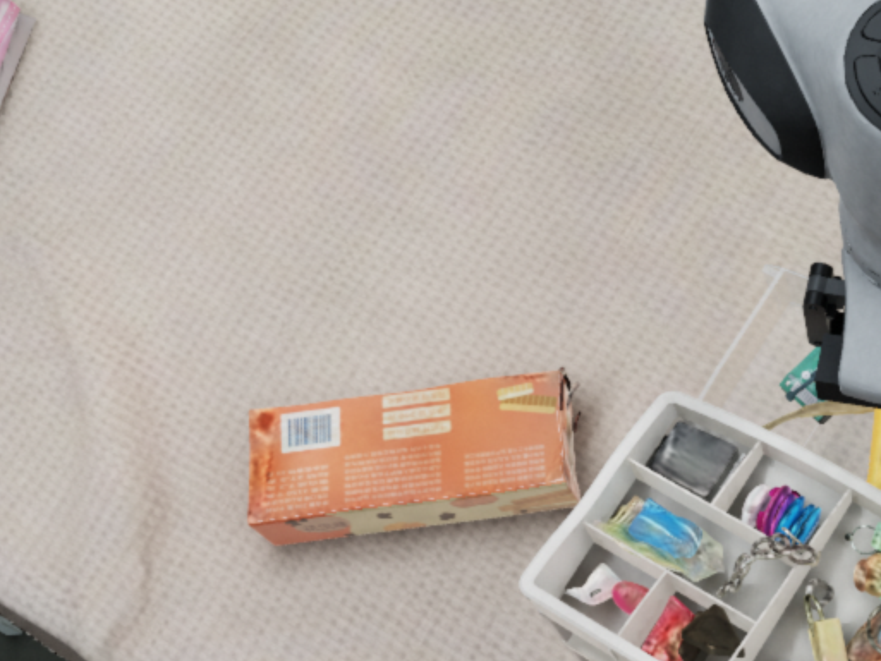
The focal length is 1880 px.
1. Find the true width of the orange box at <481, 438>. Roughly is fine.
9 centimeters
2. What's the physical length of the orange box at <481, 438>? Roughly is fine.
23 centimeters
